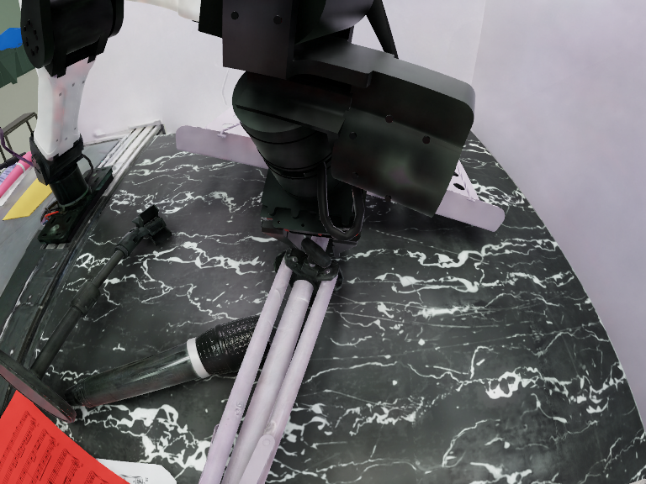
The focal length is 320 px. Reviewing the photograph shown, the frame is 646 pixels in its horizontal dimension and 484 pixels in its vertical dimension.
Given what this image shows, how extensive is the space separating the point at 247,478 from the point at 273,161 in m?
0.200

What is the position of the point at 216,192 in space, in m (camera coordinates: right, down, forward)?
(-0.163, -0.077, 0.477)

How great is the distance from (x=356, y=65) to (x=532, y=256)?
0.382m

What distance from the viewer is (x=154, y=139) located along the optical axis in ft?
2.047

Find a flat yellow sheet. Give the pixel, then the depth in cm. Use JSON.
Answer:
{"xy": [34, 193], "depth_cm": 50.9}

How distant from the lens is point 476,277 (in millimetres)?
357

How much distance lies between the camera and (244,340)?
25.8 cm

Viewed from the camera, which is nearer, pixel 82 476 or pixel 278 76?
pixel 278 76

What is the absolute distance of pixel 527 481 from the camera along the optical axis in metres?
0.190

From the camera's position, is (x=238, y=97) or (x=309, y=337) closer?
(x=238, y=97)

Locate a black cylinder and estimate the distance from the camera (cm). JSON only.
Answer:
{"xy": [226, 358], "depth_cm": 25.1}

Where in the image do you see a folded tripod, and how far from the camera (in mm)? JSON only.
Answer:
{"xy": [294, 268], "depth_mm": 295}

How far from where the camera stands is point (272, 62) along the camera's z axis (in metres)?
0.122

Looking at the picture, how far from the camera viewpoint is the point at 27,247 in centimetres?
39.6

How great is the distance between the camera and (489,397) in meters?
0.254

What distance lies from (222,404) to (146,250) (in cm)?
23.8

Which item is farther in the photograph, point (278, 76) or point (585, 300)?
point (585, 300)

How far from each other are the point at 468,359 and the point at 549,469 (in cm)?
14.5

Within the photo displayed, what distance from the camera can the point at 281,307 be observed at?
1.089 ft

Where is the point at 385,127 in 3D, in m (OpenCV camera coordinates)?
(0.029, -0.053, 0.140)
